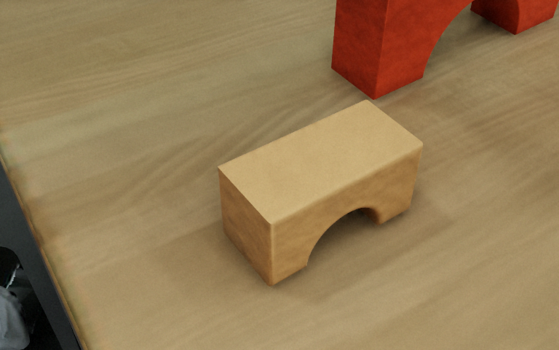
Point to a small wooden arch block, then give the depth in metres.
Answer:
(310, 193), 0.231 metres

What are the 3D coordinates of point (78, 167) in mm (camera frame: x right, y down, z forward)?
(-93, -4, 296)

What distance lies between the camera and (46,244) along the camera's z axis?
0.262 m

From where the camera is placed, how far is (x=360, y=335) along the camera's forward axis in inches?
9.17

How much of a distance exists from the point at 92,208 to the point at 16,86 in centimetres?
10.7

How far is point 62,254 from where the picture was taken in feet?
0.849

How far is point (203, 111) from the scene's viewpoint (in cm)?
32.6

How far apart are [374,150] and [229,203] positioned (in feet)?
0.197

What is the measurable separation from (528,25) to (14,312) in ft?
2.004

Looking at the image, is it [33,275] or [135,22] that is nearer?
[135,22]

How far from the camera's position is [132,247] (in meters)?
0.262

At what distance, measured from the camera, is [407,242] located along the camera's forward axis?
0.870ft

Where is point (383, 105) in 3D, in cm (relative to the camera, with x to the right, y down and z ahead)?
(5.4, -3.6, 33.2)

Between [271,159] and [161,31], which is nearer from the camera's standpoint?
[271,159]

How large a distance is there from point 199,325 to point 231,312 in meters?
0.013

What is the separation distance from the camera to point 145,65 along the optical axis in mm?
355

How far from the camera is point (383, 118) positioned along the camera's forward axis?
263mm

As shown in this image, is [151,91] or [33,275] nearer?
[151,91]
